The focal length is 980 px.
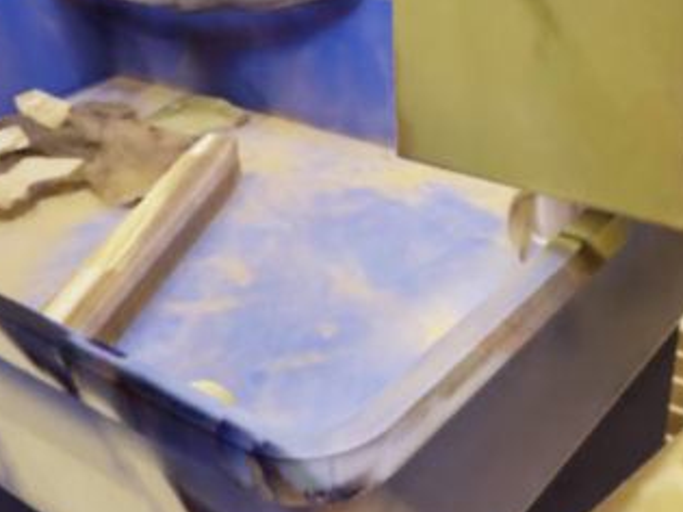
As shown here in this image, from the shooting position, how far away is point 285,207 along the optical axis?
669mm

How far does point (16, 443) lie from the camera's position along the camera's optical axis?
0.430m

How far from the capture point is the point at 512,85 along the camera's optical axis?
1.094 feet

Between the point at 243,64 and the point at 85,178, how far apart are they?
0.166m

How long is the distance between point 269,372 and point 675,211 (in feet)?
0.861

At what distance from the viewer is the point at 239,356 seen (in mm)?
534

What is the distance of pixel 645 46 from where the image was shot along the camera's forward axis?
29.6 cm

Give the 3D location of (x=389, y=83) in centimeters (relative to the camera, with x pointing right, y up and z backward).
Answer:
(3.4, 12.4, -70.5)

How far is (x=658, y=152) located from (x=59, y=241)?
1.464 ft

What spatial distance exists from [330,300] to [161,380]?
268 millimetres

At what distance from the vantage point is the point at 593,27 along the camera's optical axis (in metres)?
0.304

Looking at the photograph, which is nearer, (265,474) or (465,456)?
(265,474)

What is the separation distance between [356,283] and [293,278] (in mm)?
39

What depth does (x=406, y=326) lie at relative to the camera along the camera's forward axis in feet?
1.795

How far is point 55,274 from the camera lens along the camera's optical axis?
61.7 cm

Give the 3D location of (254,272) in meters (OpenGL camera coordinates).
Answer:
(-0.054, -0.010, -0.604)

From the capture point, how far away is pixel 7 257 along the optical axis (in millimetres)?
639

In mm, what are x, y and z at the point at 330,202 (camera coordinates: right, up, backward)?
(-8, 36, -670)

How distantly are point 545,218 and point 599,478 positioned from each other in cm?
16.4
